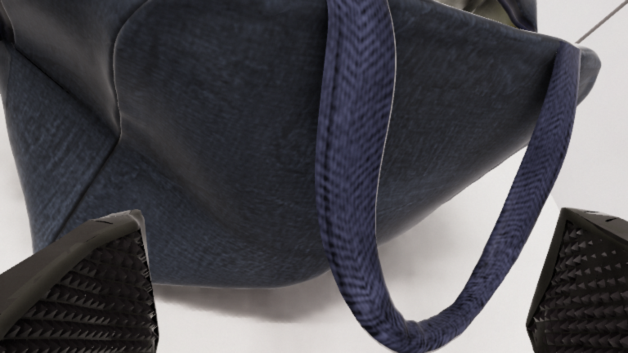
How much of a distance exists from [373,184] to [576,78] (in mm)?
108

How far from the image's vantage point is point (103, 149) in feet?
0.547

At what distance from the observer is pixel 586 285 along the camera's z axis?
0.061m

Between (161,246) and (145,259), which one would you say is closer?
(145,259)

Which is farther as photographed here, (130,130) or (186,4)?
(130,130)

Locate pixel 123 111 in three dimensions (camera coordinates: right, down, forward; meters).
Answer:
(-0.058, -0.020, 0.139)

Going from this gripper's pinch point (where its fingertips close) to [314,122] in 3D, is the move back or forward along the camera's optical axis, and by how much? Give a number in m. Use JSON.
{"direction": "forward", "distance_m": 0.059}

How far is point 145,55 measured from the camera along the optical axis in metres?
0.108

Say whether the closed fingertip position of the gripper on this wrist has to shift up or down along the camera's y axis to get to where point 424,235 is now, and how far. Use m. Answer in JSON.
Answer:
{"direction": "down", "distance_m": 0.029}

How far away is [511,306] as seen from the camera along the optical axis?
33.4 cm

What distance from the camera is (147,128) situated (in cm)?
14.6

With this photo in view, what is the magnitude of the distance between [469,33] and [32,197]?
0.174 m

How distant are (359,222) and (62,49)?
10.7cm

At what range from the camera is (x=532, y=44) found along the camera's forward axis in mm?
156

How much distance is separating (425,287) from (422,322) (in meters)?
0.171

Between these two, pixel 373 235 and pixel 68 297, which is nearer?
pixel 68 297

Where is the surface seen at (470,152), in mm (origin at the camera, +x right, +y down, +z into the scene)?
(64, -10, 185)

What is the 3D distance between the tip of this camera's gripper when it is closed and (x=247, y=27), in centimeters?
5.9

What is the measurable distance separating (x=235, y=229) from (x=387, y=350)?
142 millimetres

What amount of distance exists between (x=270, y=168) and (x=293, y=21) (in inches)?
1.89

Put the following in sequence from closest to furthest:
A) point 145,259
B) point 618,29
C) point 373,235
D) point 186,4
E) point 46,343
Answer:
point 46,343, point 145,259, point 186,4, point 373,235, point 618,29

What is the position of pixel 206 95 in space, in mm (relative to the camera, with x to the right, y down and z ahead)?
(-27, -21, 115)

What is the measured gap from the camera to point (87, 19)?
0.369 feet

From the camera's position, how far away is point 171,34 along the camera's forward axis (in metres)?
0.103

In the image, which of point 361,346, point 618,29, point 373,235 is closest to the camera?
point 373,235

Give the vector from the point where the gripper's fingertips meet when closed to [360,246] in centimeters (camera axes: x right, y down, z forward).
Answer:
(0.7, 0.4, 4.7)

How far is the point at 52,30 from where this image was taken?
0.132 metres
